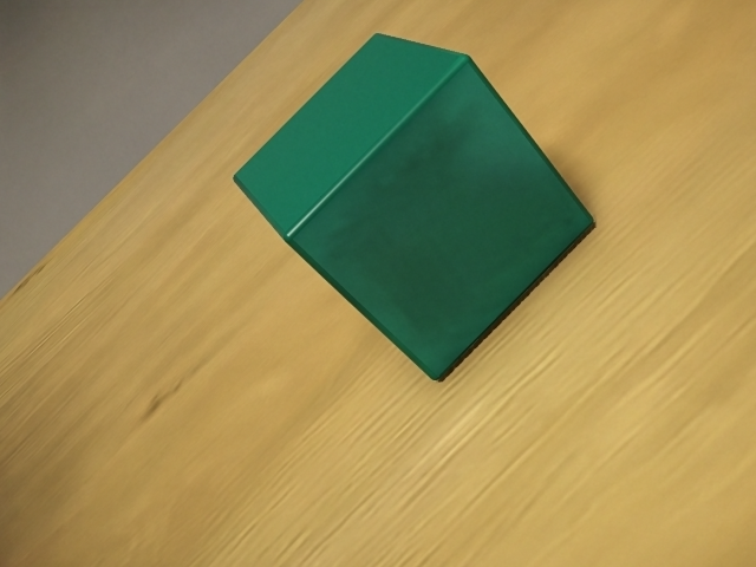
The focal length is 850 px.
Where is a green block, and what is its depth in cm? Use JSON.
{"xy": [423, 213], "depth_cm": 16.9}
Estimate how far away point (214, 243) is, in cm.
33.0
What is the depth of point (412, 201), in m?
0.167
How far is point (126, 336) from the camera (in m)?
0.327
